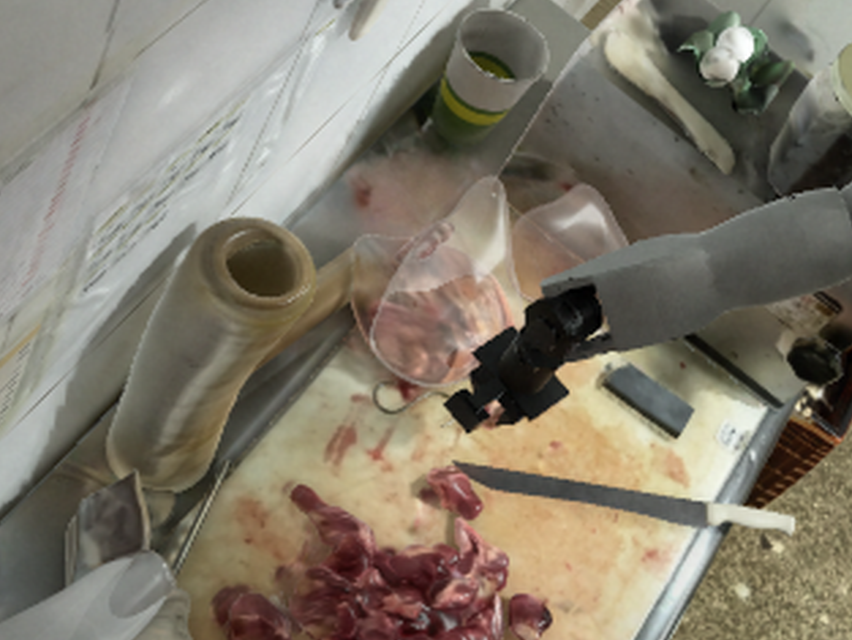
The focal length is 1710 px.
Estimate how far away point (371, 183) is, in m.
2.202
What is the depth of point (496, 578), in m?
1.953
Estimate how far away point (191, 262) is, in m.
1.577
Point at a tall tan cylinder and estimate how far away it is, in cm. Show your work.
Pixel: (259, 303)
Edge pixels: (149, 320), (244, 379)
Span in the image = √((244 - 149)² + (379 - 320)²) = 112 px
Physical span ≈ 10.8 cm
Distance = focal length × physical span / span in the image = 1710 × 10.8 / 112 = 164.9 cm
